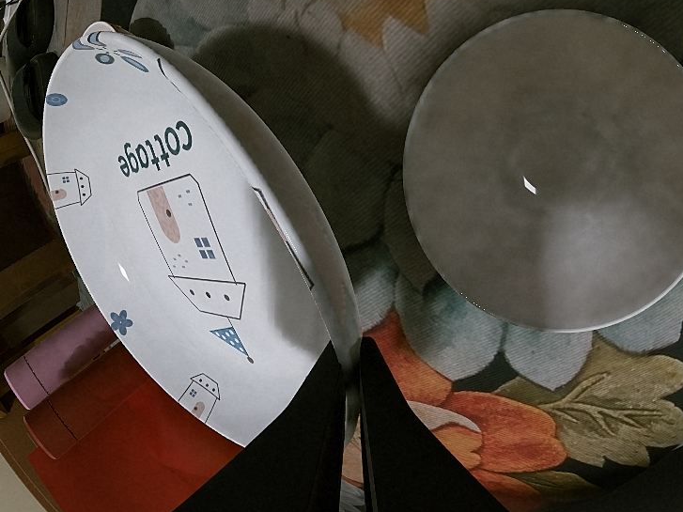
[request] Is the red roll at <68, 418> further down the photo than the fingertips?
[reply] yes
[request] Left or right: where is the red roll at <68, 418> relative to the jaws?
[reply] left
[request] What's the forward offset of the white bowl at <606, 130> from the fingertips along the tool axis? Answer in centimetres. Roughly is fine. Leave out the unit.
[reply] 5
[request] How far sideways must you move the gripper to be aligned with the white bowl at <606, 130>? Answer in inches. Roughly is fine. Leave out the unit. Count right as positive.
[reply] 4
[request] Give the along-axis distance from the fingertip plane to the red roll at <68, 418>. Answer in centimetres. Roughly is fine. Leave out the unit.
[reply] 6
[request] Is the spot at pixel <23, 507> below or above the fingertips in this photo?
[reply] below
